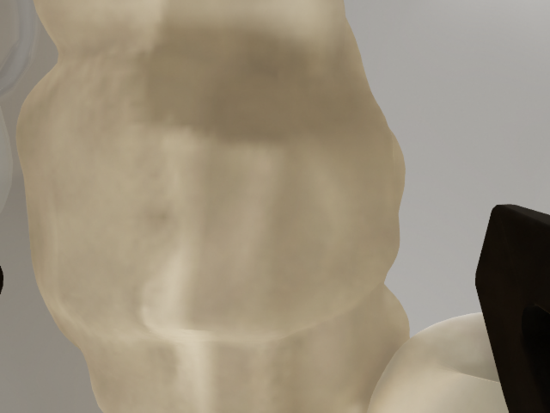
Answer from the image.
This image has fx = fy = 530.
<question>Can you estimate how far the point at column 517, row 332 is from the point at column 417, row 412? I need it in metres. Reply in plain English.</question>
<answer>0.021 m or so.</answer>
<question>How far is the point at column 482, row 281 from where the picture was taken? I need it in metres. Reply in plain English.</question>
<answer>It's roughly 0.078 m from the lens.</answer>
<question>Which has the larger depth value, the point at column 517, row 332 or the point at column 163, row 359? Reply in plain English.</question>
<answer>The point at column 163, row 359 is further away.</answer>
